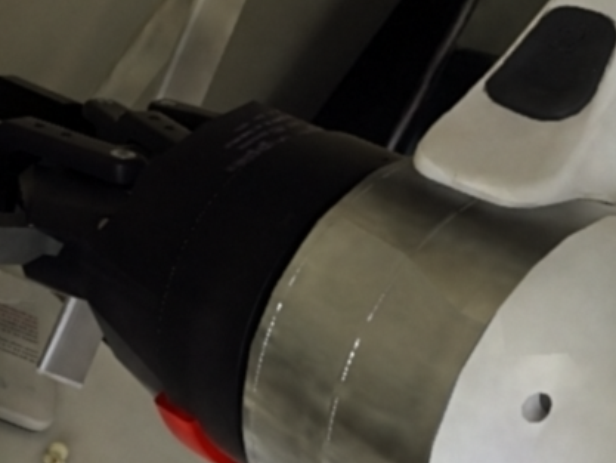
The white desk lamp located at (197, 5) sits 94cm from the camera.
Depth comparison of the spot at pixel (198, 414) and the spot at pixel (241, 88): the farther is the spot at pixel (241, 88).
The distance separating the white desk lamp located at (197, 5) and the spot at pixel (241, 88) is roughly 114cm.
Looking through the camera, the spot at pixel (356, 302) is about 27cm away.
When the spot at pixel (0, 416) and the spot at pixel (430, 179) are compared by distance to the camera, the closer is the spot at pixel (430, 179).
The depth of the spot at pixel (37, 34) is 139cm.
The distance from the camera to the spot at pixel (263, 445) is 28cm.
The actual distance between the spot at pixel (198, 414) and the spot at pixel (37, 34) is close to 113cm.
